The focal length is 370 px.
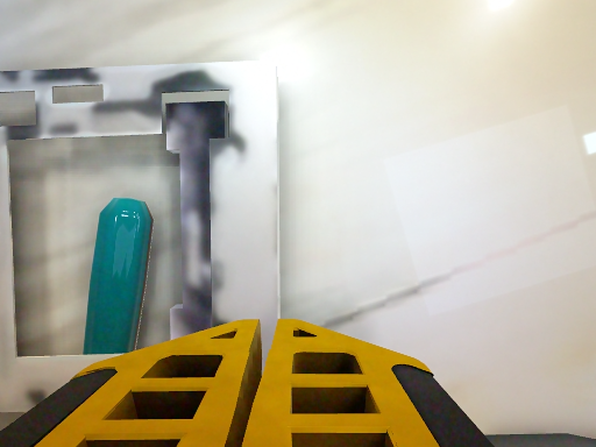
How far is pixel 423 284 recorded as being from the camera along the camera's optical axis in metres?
0.17

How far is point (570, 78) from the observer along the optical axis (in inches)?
6.68

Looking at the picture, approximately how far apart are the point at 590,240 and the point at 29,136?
0.24 m

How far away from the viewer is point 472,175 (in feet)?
0.56

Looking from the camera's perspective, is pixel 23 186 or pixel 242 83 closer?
pixel 242 83

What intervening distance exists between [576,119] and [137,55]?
0.660ft

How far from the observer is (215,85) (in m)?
0.15

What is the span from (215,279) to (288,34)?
4.46 inches

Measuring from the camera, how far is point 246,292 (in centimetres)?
14.7

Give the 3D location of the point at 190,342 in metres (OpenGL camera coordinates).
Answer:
(-0.020, -0.022, -0.069)

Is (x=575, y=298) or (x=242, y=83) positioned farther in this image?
(x=575, y=298)

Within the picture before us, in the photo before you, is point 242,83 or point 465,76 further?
point 465,76

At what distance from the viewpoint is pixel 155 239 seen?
0.17 m

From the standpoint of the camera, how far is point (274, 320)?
0.15 meters

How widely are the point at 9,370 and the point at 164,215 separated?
84 mm

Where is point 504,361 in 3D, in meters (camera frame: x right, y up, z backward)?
(0.095, -0.063, -0.171)

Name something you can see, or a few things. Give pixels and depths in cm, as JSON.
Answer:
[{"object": "teal handled screwdriver", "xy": [121, 306], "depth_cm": 15.0}]

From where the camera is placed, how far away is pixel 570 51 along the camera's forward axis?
0.17 meters
